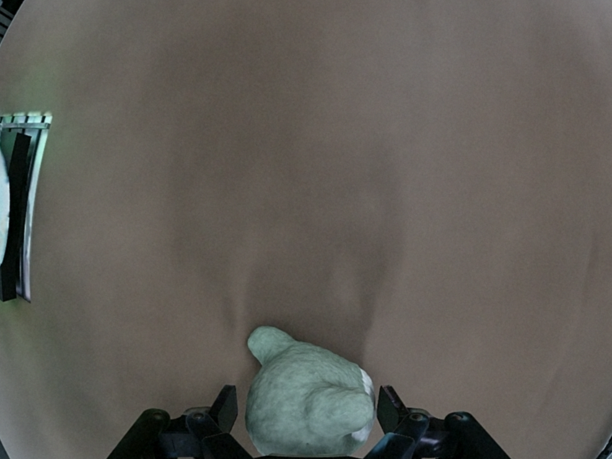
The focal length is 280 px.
what depth is the green plush toy seen at (301, 379) at
Use cm.
about 12.4 cm

Camera-to-spot at pixel (122, 78) range in cm?
about 17.7 cm

how far is the green plush toy seen at (301, 379) from the spot at pixel (512, 376) in real life
Use cm.
about 20.9 cm

Could you work out the distance between the spot at pixel (496, 363) and the spot at pixel (446, 430) in cm?
about 14.1 cm

How far does the spot at pixel (266, 104) lie from the point of view of this shot in cm?
about 17.7 cm

